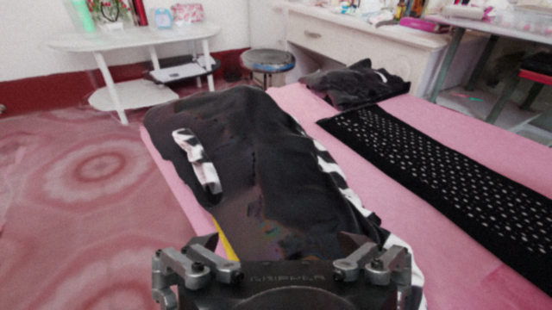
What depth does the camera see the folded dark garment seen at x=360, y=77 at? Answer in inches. Its depth is about 33.2 inches.
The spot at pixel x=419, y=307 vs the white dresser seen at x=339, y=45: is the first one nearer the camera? yes
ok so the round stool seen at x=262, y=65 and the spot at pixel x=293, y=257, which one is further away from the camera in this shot I'd go with the round stool seen at x=262, y=65.
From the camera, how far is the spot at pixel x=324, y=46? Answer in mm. It's about 1320 millimetres away.
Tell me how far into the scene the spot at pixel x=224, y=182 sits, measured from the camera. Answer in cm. Close to 41.7 centimetres.
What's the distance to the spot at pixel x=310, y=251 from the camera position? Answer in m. Roughly 0.288 metres from the viewpoint.
